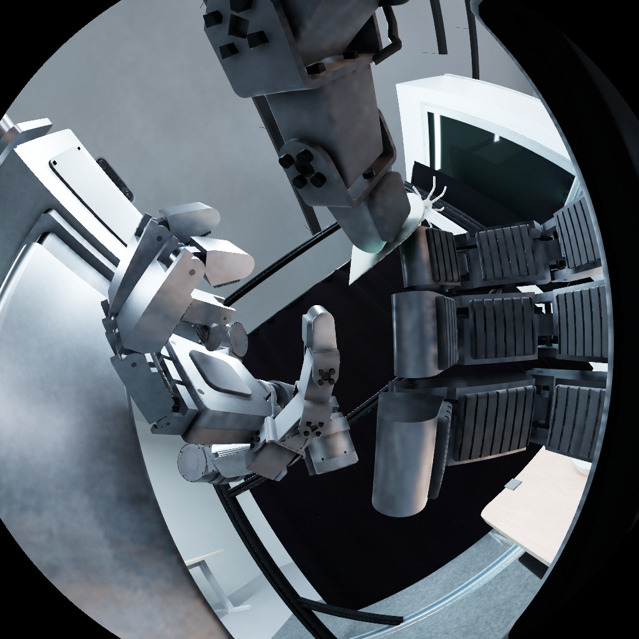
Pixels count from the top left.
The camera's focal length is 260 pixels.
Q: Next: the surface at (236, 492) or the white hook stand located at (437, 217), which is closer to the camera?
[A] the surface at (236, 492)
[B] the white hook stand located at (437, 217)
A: B
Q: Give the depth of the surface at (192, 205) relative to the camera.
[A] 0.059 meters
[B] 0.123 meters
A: B
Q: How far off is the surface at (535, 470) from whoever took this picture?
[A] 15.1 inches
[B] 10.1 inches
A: B
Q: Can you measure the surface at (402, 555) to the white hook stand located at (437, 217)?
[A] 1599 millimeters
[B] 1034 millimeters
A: A
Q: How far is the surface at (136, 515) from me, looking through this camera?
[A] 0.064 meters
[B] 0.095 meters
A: B
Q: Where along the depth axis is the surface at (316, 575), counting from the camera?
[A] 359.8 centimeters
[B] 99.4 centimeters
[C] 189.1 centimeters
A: B
